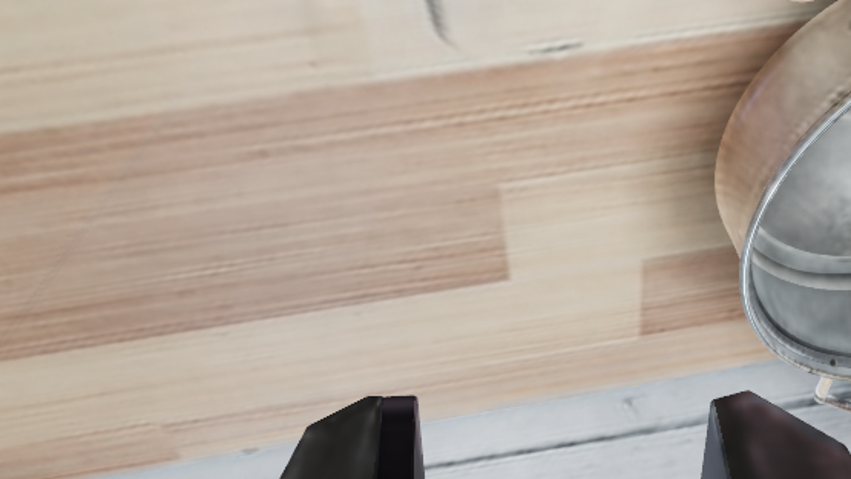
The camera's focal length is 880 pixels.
(1) How far should the hand move laterally to line up with the surface at (457, 358)?
Solution: Left 21mm
(2) How far should the hand move laterally to line up with the surface at (591, 109)?
Solution: Right 8mm
(3) how far do I still have to push forward to be even with the surface at (457, 358)
Solution: 91mm
(4) How far ahead of your fingertips is the surface at (591, 109), counting only the way the gripper faces?
Solution: 84mm
